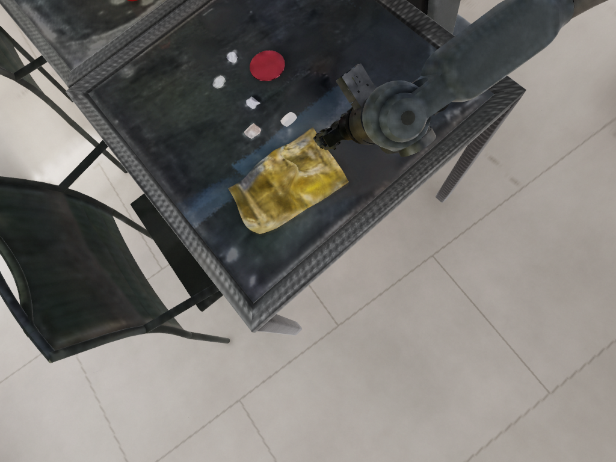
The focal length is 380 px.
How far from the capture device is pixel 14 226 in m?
0.855

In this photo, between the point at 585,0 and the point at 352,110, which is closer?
the point at 585,0

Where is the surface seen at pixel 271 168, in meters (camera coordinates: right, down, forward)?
(-0.082, -0.142, 0.869)

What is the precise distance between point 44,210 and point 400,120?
2.891 feet

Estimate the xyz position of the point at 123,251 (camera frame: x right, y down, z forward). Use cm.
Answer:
(-54.6, 6.1, 113.9)

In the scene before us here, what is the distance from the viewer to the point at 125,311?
899 millimetres

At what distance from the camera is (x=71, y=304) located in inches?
31.95

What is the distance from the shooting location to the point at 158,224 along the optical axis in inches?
46.73

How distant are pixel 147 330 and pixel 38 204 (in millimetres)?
409

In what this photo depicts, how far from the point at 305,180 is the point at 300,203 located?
2.16 inches

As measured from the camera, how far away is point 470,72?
0.491 m

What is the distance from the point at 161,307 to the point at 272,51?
756mm

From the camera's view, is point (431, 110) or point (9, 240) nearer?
point (431, 110)

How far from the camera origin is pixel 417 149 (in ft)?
1.790

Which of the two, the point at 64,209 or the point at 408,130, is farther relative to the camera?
the point at 64,209

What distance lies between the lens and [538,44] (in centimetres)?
48.5

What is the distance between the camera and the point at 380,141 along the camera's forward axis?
0.538 metres
